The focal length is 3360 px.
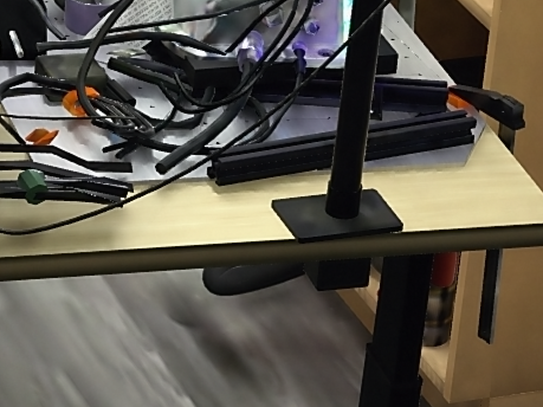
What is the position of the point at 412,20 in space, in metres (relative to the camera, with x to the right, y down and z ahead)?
(0.144, -0.187, 3.441)

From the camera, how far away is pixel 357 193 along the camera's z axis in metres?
2.96

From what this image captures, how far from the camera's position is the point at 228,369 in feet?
14.79

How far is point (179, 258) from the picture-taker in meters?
2.91

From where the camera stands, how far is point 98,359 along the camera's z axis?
4.50 meters

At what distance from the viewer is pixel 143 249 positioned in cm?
289.5

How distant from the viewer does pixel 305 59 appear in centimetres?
314.9

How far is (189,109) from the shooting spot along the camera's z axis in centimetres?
307.0

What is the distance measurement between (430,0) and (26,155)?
174.4 cm

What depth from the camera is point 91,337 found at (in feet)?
14.93

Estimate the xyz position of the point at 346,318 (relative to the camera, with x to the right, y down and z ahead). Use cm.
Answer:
(10.3, 15.9, 465.5)

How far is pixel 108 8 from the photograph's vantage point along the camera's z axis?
10.200 ft

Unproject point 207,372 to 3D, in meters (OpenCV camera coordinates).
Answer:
(-0.085, 0.225, 4.499)
